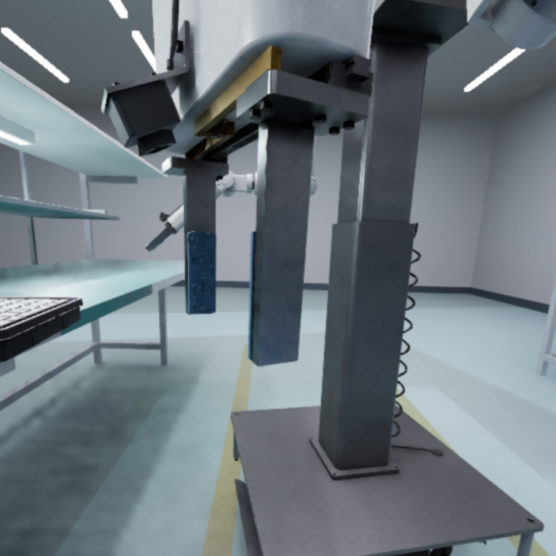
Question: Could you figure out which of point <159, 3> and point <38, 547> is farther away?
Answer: point <38, 547>

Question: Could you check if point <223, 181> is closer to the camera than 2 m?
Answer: Yes.

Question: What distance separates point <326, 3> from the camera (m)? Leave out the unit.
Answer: 0.109

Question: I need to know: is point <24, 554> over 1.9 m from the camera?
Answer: No.

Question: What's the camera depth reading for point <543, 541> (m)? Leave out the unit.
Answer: 0.981

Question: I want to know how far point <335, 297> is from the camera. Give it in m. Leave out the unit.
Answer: 0.831

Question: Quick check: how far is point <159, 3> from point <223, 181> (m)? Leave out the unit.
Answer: 0.959

